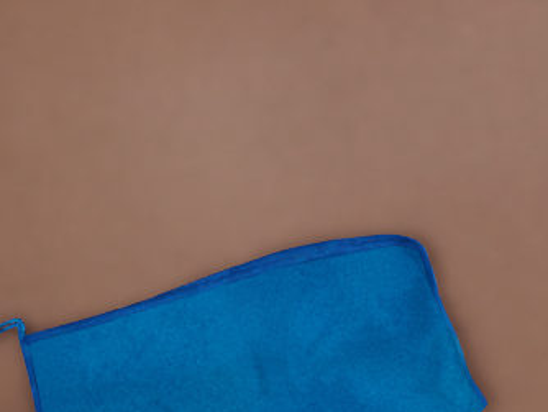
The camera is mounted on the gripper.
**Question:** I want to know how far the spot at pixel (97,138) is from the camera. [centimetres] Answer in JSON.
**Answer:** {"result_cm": 63.1}

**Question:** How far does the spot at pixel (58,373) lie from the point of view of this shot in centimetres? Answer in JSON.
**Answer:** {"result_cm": 62.6}

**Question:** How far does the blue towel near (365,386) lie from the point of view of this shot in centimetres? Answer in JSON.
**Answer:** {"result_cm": 62.0}

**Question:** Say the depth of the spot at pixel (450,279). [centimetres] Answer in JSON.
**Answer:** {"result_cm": 62.4}

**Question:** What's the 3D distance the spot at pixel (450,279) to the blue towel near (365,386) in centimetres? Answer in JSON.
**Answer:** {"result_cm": 9.5}

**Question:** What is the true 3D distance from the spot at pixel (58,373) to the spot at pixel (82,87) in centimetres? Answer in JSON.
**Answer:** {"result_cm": 20.0}

